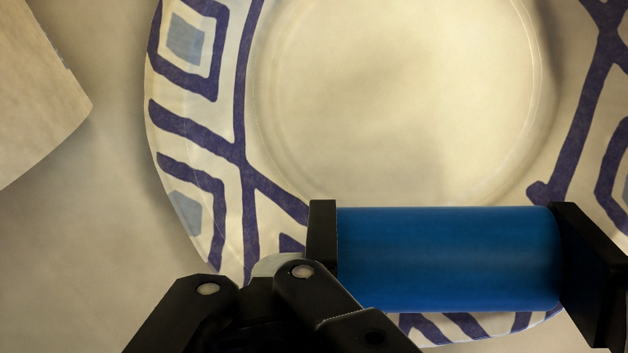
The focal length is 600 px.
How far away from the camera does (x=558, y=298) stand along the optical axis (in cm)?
15.4

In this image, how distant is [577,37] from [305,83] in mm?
84

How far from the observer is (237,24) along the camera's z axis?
16.7cm

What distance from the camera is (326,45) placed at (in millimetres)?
186

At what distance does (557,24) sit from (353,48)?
0.06 meters

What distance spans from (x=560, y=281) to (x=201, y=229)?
97 millimetres

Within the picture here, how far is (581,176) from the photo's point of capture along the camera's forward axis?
0.605 feet

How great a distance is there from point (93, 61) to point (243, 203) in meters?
0.07

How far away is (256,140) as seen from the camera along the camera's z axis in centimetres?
19.6

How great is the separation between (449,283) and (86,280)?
0.14 metres

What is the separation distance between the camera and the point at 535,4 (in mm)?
181

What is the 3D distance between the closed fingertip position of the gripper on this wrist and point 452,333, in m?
0.04

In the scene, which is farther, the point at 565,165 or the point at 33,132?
the point at 565,165

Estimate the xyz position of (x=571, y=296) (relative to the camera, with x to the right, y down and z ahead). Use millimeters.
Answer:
(63, 29, 146)

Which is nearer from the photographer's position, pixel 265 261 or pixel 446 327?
pixel 265 261

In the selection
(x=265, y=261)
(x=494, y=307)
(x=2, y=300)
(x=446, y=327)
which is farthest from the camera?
(x=2, y=300)

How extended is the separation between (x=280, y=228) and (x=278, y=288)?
77 millimetres

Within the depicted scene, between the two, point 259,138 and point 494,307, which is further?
point 259,138

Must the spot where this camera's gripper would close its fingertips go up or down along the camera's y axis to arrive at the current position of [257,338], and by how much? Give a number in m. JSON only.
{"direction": "down", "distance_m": 0.018}

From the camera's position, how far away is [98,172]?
207 mm

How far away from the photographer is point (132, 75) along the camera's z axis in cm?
19.3

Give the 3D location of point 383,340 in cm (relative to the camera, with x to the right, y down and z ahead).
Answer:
(1.1, 2.6, 9.3)

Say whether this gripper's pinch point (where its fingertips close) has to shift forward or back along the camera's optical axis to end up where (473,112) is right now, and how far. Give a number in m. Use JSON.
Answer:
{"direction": "forward", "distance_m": 0.023}

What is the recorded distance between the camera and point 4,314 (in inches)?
9.04

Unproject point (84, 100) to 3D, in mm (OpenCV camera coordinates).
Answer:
(-65, -22, 170)

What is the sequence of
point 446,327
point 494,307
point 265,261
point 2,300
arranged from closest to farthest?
1. point 265,261
2. point 494,307
3. point 446,327
4. point 2,300

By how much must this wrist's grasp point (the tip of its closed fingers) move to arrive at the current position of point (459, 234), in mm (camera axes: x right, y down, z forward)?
(3, 1, -18)
